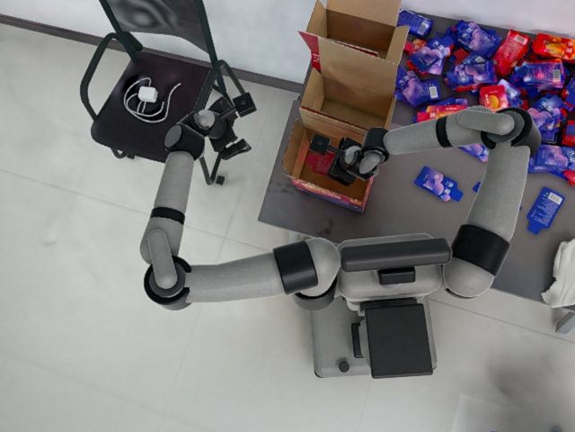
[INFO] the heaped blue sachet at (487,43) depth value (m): 1.45
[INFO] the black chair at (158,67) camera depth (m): 2.01
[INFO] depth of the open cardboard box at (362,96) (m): 1.41
